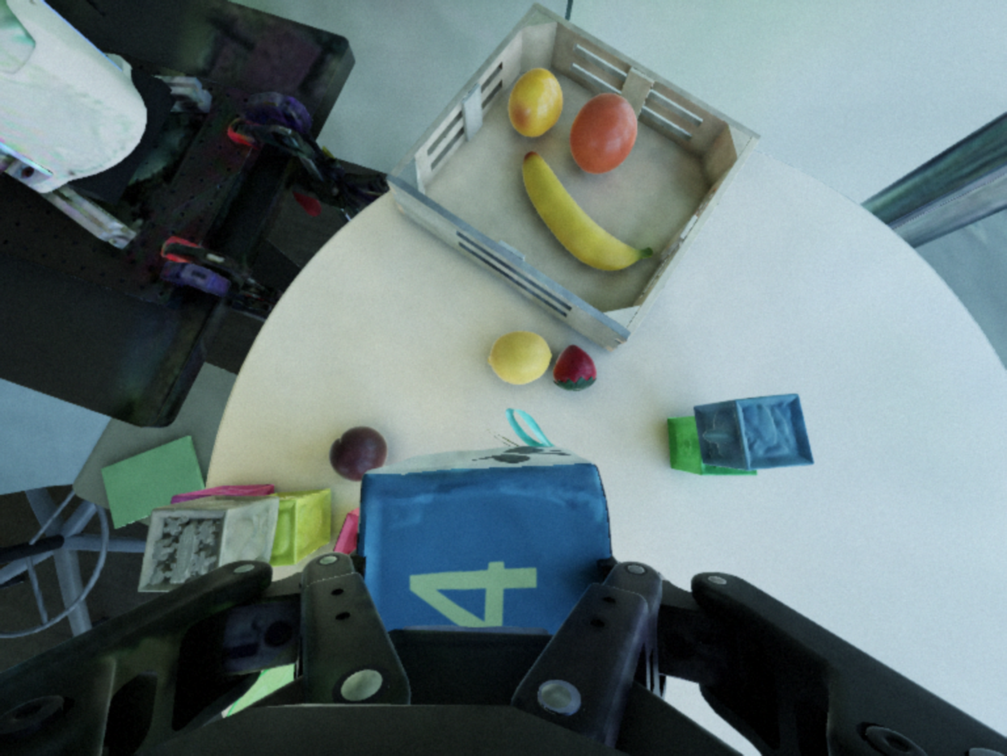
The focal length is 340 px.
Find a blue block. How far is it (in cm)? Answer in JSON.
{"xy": [755, 427], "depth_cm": 26.3}
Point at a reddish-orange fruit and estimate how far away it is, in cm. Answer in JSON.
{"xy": [611, 127], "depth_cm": 34.6}
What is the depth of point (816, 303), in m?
0.396
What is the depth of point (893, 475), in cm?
36.7
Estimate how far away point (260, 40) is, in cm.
47.9
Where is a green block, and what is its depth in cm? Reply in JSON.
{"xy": [683, 460], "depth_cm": 34.3}
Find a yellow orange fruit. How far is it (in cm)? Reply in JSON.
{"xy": [538, 97], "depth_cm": 36.3}
